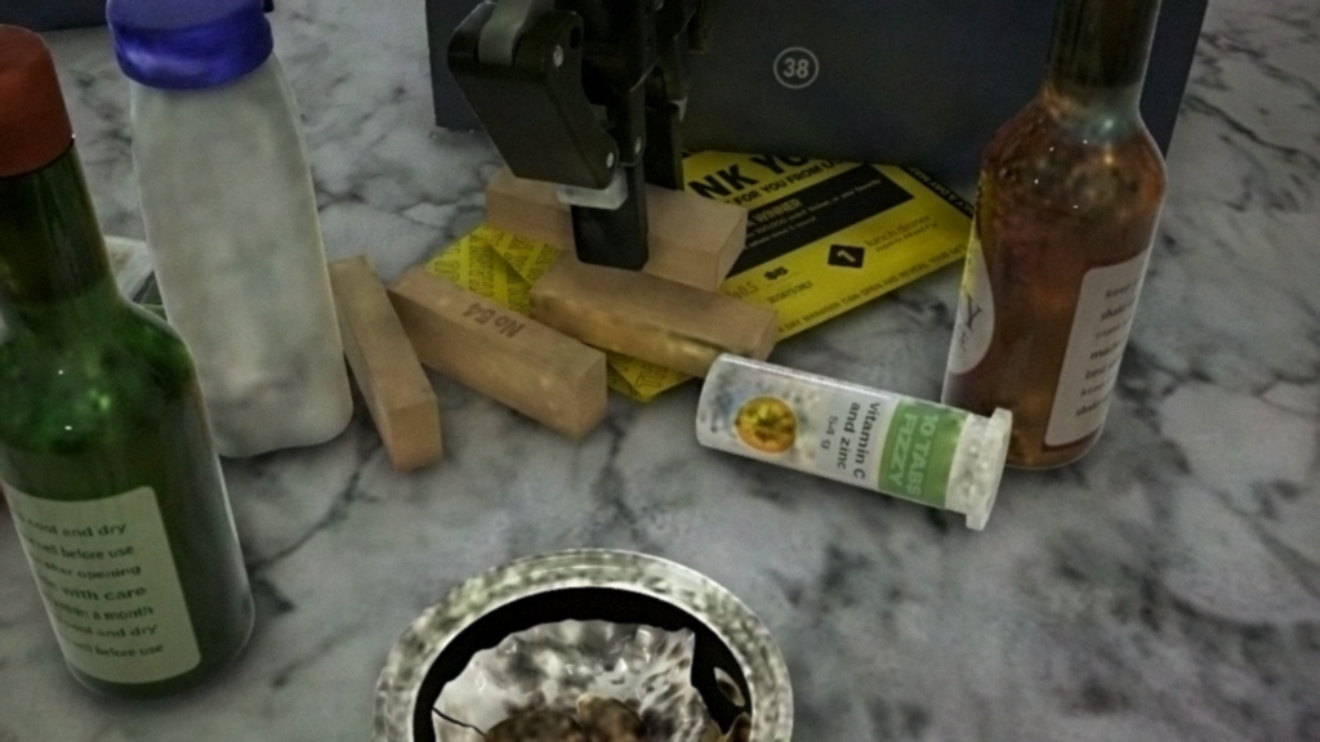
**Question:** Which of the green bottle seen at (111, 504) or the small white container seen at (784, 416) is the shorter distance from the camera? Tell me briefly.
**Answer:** Going with the green bottle.

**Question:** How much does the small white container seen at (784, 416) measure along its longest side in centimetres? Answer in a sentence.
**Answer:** I'd say 7 cm.

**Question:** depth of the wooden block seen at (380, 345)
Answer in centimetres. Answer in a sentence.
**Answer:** The depth is 48 cm.

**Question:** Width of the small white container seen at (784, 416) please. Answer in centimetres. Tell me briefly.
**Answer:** Approximately 3 cm.

